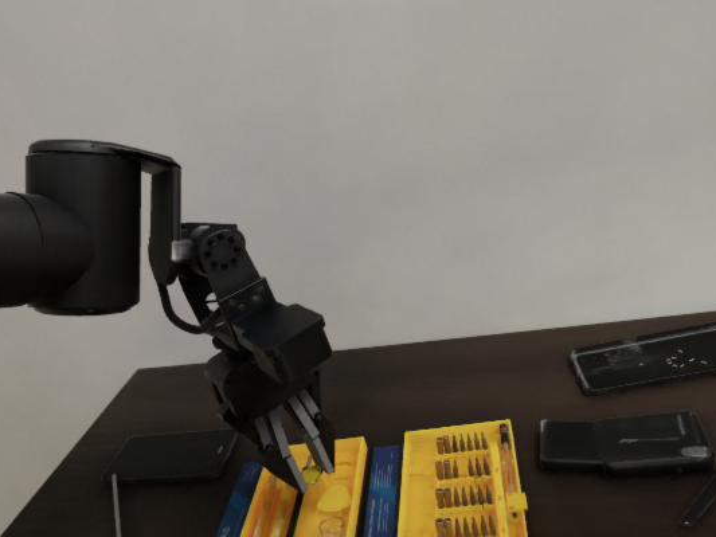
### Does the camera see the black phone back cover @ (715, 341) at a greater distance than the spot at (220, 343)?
Yep

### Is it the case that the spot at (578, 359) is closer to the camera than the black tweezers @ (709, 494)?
Nope

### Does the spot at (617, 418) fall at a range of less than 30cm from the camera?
Nope

